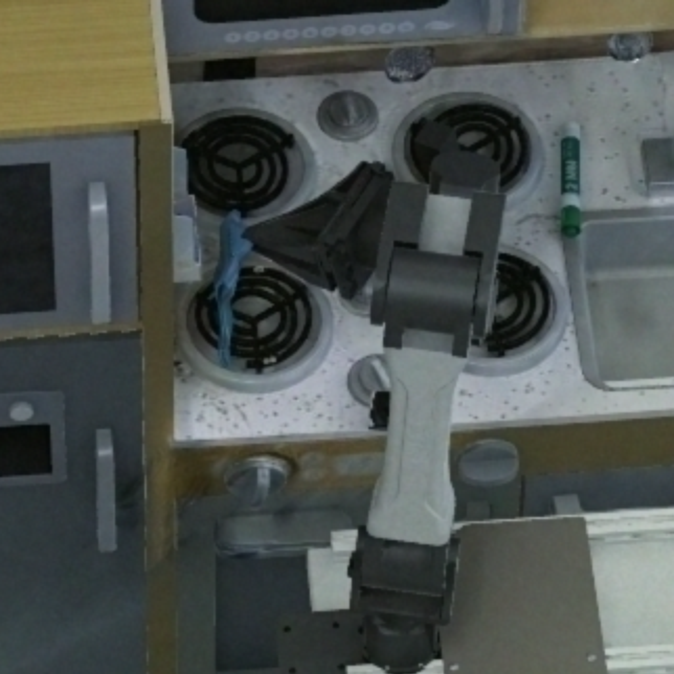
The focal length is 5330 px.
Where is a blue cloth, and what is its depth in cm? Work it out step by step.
Pixel: (233, 245)
Opposite edges: (219, 363), (239, 213)
Size in pixels = √((239 - 219)² + (363 - 213)²) = 151 px
Real size ≈ 12.8 cm
Distance from the camera = focal length × real size / size in pixels = 5330 × 12.8 / 151 = 451.8 cm
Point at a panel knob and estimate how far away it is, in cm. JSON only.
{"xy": [268, 480], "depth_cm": 456.5}
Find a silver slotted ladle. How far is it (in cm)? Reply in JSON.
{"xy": [407, 78], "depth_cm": 468.8}
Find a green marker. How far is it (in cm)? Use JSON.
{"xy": [570, 132], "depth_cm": 469.0}
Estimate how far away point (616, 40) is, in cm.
467.3
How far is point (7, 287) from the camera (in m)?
4.336
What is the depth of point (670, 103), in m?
4.727
